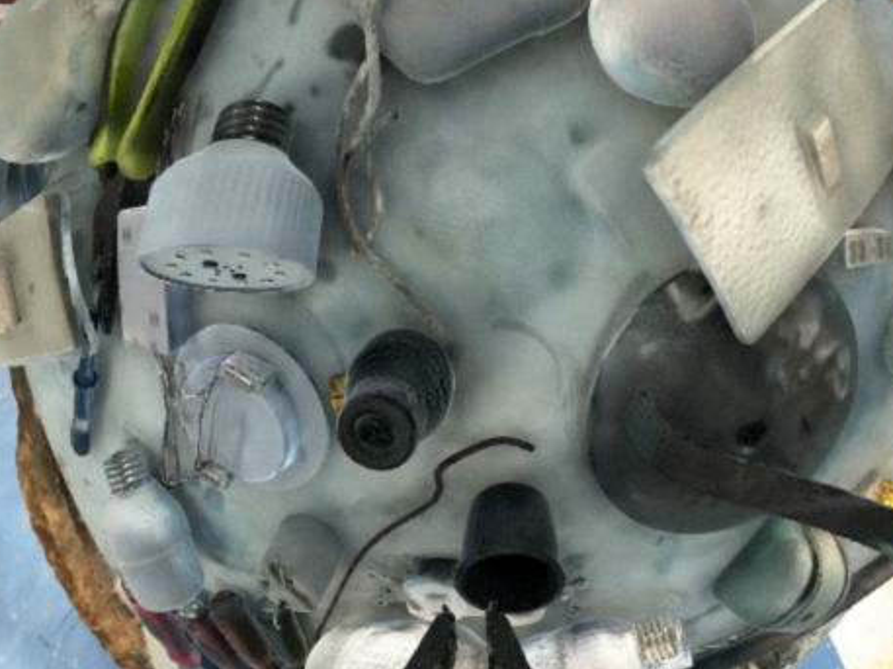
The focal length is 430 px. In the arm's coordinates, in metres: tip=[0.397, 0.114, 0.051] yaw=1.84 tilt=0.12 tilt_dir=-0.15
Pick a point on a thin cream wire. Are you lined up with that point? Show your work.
Thin cream wire: at (368, 63)
Going straight down, the gripper lands at: (481, 512)
Gap right in the picture ~ -0.025 m
Gap up in the picture ~ 0.150 m
Picture right, in the arm's axes = (cos(yaw), sin(yaw)) = (cos(1.84), sin(1.84)) = (-0.266, 0.964)
Picture up, in the arm's axes = (-sin(yaw), cos(yaw)) = (-0.964, -0.266)
Move = gap right * picture right + gap up * picture up = -0.025 * (-0.266, 0.964) + 0.150 * (-0.964, -0.266) = (-0.138, -0.064) m
Target = tip + move = (0.397, 0.114) + (-0.138, -0.064) = (0.259, 0.050) m
Distance to move = sqrt((-0.138)**2 + (-0.064)**2) = 0.152 m
Lined up (within 0.02 m)? 0.152 >= 0.02, so no
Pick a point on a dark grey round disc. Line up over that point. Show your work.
Dark grey round disc: at (688, 413)
Going straight down, the gripper lands at: (481, 512)
Gap right in the picture ~ 0.074 m
Gap up in the picture ~ 0.047 m
Picture right, in the arm's axes = (cos(yaw), sin(yaw)) = (cos(1.84), sin(1.84)) = (-0.266, 0.964)
Picture up, in the arm's axes = (-sin(yaw), cos(yaw)) = (-0.964, -0.266)
Move = gap right * picture right + gap up * picture up = 0.074 * (-0.266, 0.964) + 0.047 * (-0.964, -0.266) = (-0.065, 0.059) m
Target = tip + move = (0.397, 0.114) + (-0.065, 0.059) = (0.332, 0.173) m
Distance to move = sqrt((-0.065)**2 + 0.059**2) = 0.088 m
Already lined up (within 0.02 m)? 0.088 >= 0.02, so no
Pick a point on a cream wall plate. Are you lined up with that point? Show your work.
Cream wall plate: at (778, 212)
Going straight down, the gripper lands at: (481, 512)
Gap right in the picture ~ 0.082 m
Gap up in the picture ~ 0.120 m
Picture right, in the arm's axes = (cos(yaw), sin(yaw)) = (cos(1.84), sin(1.84)) = (-0.266, 0.964)
Picture up, in the arm's axes = (-sin(yaw), cos(yaw)) = (-0.964, -0.266)
Move = gap right * picture right + gap up * picture up = 0.082 * (-0.266, 0.964) + 0.120 * (-0.964, -0.266) = (-0.137, 0.047) m
Target = tip + move = (0.397, 0.114) + (-0.137, 0.047) = (0.260, 0.161) m
Distance to move = sqrt((-0.137)**2 + 0.047**2) = 0.145 m
Lined up (within 0.02 m)? 0.145 >= 0.02, so no
